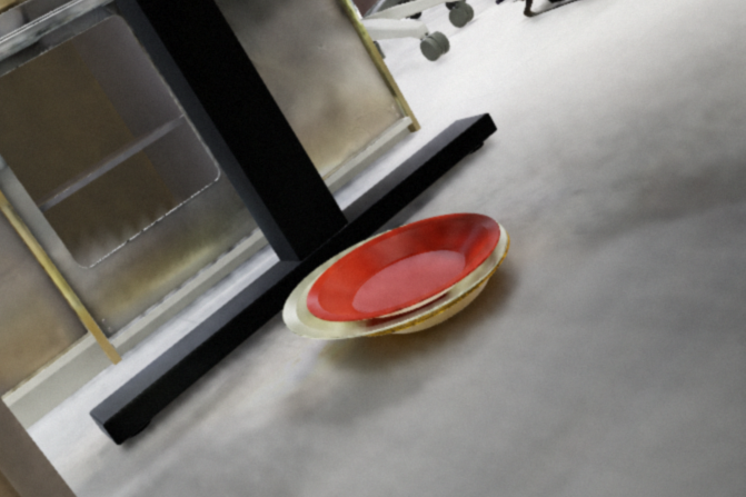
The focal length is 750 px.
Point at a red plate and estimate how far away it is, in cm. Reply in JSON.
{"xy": [409, 280], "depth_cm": 66.2}
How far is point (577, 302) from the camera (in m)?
0.534
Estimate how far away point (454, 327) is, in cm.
60.0
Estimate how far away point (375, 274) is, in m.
0.710
